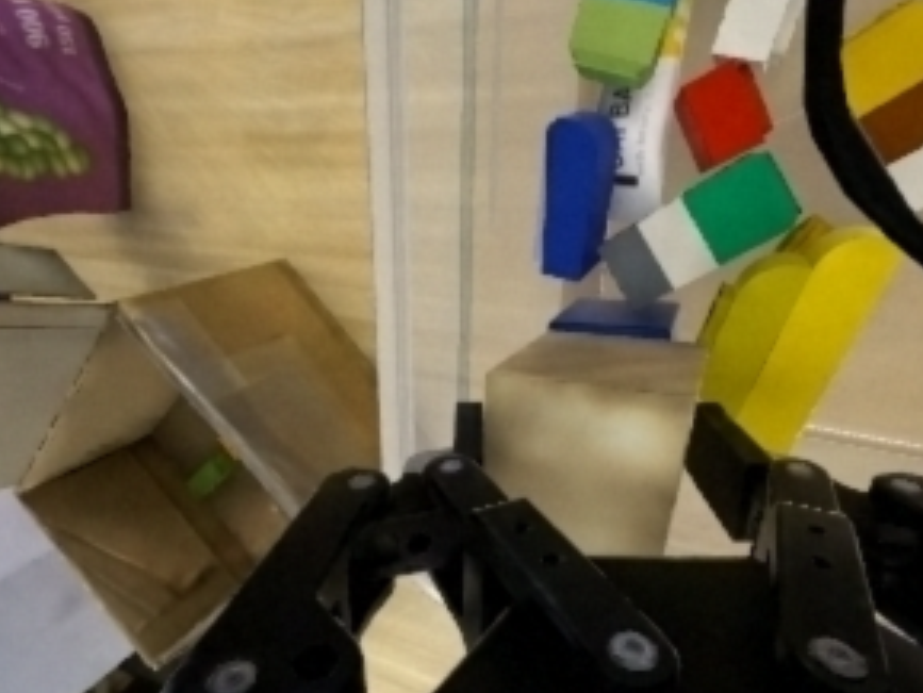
> What is the distance that the fingertips are from the long blue block near 589,170? No need to be exact. Write numbers in words.
Eleven centimetres.
> What is the distance that the fingertips are from the white block near 742,30? No need to be exact. Write numbers in words.
Fifteen centimetres.
> What is the distance that the fingertips are from the red block near 729,106? No need to be exact. Write numbers in words.
Thirteen centimetres.
